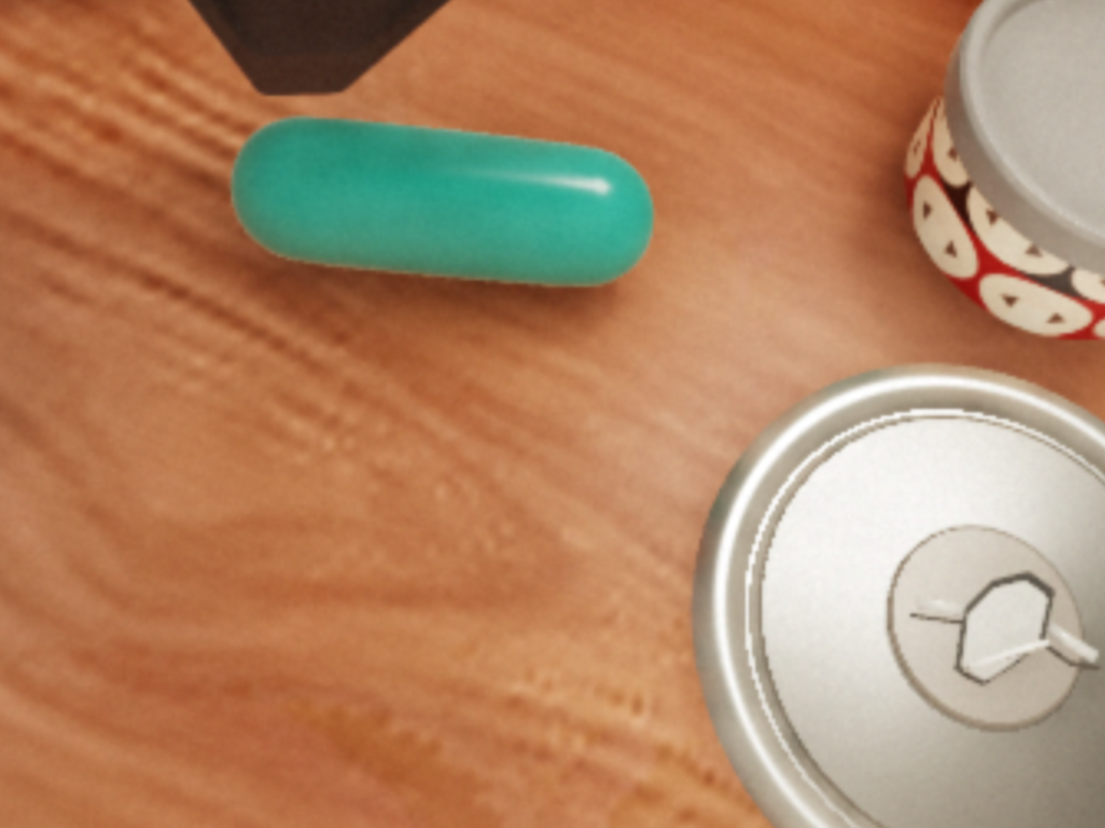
From the image, the width of the teal capsule-shaped toy is estimated at 2.5 centimeters.
The maximum extent of the teal capsule-shaped toy is roughly 7.0 centimeters.
Relative to the camera, the silver cover sits at a depth of 22.5 centimeters.
Relative to the camera, the teal capsule-shaped toy sits at a depth of 21.5 centimeters.
